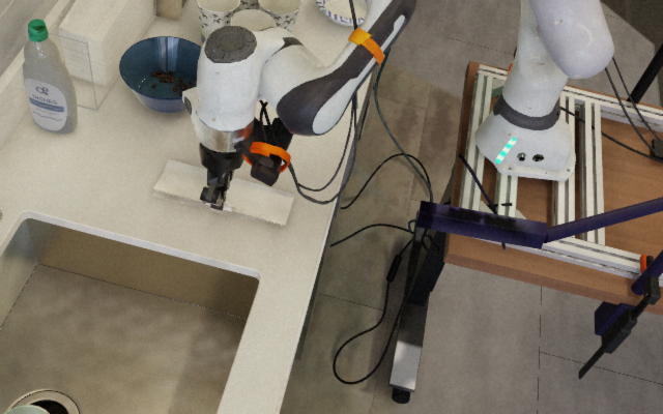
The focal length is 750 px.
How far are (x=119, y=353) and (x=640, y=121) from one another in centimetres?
130.1

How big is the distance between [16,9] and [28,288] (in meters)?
0.484

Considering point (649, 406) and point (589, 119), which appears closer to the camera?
point (589, 119)

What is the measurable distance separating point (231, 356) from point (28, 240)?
406mm

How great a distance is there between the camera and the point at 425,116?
2.793 meters

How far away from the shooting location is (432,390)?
2103mm

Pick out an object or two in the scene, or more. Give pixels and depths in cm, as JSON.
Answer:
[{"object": "blue bowl", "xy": [133, 63], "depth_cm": 143.5}, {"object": "white napkin", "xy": [250, 197], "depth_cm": 132.2}, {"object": "dish soap bottle", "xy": [44, 65], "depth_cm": 122.3}]

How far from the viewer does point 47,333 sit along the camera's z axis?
4.227 feet

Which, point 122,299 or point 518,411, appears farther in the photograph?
point 518,411

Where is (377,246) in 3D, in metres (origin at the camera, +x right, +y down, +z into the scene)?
(0.147, 0.127, 2.385)

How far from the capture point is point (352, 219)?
7.994 feet

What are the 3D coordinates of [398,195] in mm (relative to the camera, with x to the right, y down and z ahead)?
(226, -40, 2533)

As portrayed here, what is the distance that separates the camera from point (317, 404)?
79.76 inches

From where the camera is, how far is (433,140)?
2.722 m

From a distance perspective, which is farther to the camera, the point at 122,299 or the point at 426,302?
the point at 426,302

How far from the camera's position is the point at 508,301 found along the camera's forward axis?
2.330 m

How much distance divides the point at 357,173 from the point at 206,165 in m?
1.434

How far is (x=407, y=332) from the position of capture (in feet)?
6.733
